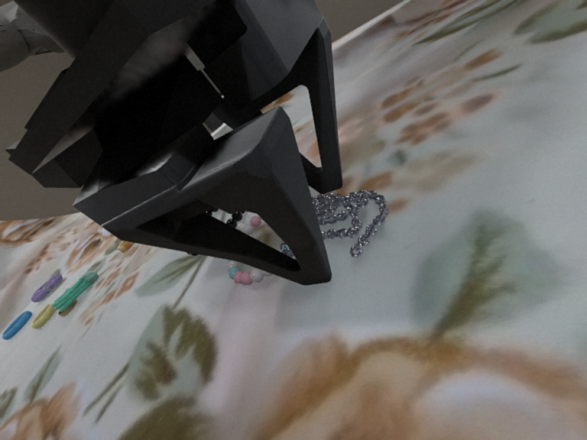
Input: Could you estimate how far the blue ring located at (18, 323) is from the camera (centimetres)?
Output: ~38.7 cm
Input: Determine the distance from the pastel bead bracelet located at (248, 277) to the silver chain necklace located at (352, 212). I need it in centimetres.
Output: ~6.3 cm
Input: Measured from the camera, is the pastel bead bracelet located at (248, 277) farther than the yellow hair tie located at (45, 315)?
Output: Nope
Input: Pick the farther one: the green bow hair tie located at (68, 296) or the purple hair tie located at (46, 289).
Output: The purple hair tie
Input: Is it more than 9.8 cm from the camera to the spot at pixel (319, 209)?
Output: Yep
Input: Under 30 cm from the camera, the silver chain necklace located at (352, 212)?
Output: Yep
